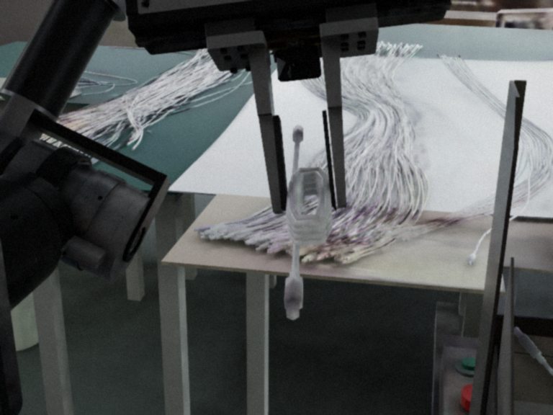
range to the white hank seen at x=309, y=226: 0.321 metres
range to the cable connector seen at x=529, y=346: 0.541 metres
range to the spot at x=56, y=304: 1.532 metres
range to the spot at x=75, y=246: 0.604 metres
